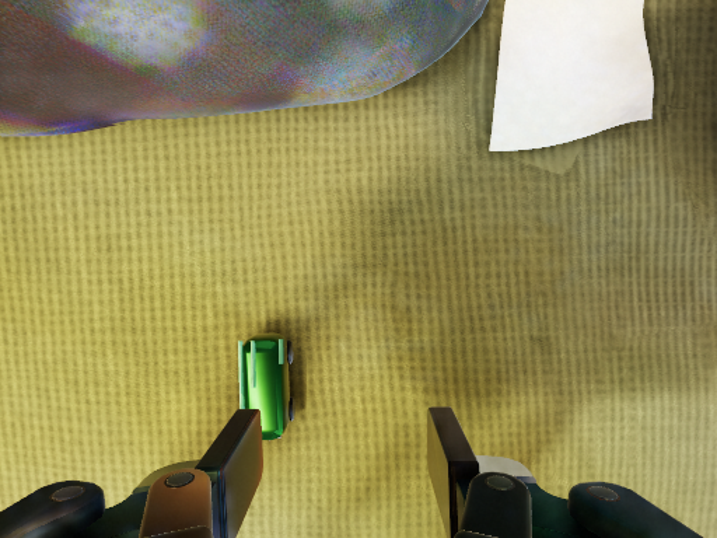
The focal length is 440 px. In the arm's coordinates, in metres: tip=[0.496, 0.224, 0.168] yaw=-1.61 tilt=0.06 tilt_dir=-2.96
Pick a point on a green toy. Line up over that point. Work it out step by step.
Green toy: at (265, 395)
Going straight down, the gripper lands at: (349, 327)
Error right in the picture ≈ -0.046 m
Error up in the picture ≈ -0.030 m
Picture right, in the arm's axes = (cos(yaw), sin(yaw)) = (cos(-1.61), sin(-1.61)) = (-0.039, -0.999)
Picture up, in the arm's axes = (-sin(yaw), cos(yaw)) = (0.999, -0.039)
Move = error right · picture right + error up · picture up = -0.046 · (-0.039, -0.999) + (-0.030) · (0.999, -0.039) = (-0.028, 0.047) m
Goal = tip + move = (0.496, 0.224) + (-0.028, 0.047) = (0.468, 0.271) m
Distance to move = √((-0.028)² + 0.047²) = 0.055 m
Lined up to begin with (within 0.02 m)? 0.055 ≥ 0.02, so no
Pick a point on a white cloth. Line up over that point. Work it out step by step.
White cloth: at (555, 80)
Going straight down, the gripper lands at: (349, 327)
Error right in the picture ≈ 0.121 m
Error up in the picture ≈ 0.146 m
Picture right, in the arm's axes = (cos(yaw), sin(yaw)) = (cos(-1.61), sin(-1.61)) = (-0.039, -0.999)
Picture up, in the arm's axes = (-sin(yaw), cos(yaw)) = (0.999, -0.039)
Move = error right · picture right + error up · picture up = 0.121 · (-0.039, -0.999) + 0.146 · (0.999, -0.039) = (0.141, -0.127) m
Goal = tip + move = (0.496, 0.224) + (0.141, -0.127) = (0.637, 0.097) m
Distance to move = √(0.141² + (-0.127)²) = 0.190 m
Lined up to begin with (within 0.02 m)? 0.190 ≥ 0.02, so no
